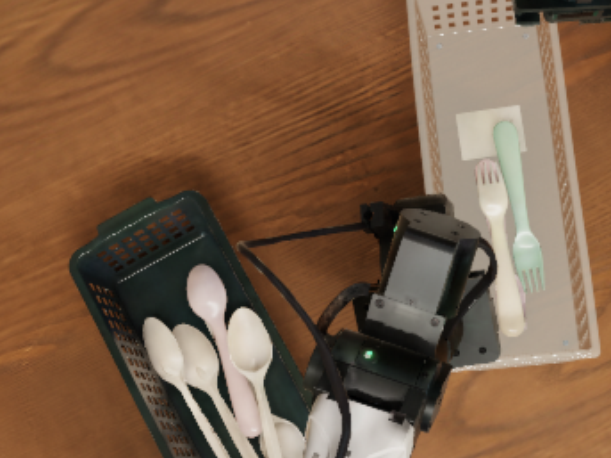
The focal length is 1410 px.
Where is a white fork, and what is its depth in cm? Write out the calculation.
Position in the image: (515, 327)
Edges: (490, 183), (515, 336)
Size in pixels = √((515 - 490)² + (336 - 183)²) = 155 px
Physical size ≈ 13.7 cm
Depth = focal length × physical size / size in pixels = 1410 × 13.7 / 155 = 124.6 cm
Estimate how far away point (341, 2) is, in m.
1.329
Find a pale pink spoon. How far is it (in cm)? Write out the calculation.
Position in the image: (203, 302)
Edges: (196, 265), (253, 436)
Size in pixels = √((253 - 196)² + (436 - 265)²) = 180 px
Physical size ≈ 16.0 cm
Depth = focal length × physical size / size in pixels = 1410 × 16.0 / 180 = 125.3 cm
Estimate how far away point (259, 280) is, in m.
1.263
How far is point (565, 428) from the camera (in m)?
1.218
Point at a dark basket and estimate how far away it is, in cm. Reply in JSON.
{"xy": [168, 280], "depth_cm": 126.2}
